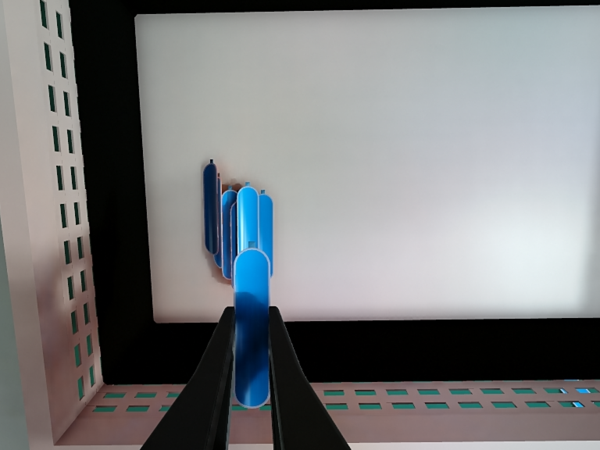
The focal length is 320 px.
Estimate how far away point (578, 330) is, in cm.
21.7
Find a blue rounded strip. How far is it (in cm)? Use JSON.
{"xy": [251, 226], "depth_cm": 21.4}
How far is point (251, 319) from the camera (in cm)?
12.6
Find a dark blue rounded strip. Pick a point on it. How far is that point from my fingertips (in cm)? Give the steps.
Where the fingertips would meet: pixel (251, 315), depth ≈ 12.4 cm
Dark blue rounded strip: pixel (208, 180), depth ≈ 21.7 cm
Ahead = object depth − fingertip depth = 21.7 − 12.4 = 9.3 cm
Right of the fingertips ≈ -3.1 cm
Down from the fingertips ≈ -6.5 cm
Straight-line distance = √(ahead² + right² + down²) = √(9.3² + (-3.1)² + (-6.5)²) = 11.8 cm
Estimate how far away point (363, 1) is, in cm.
19.7
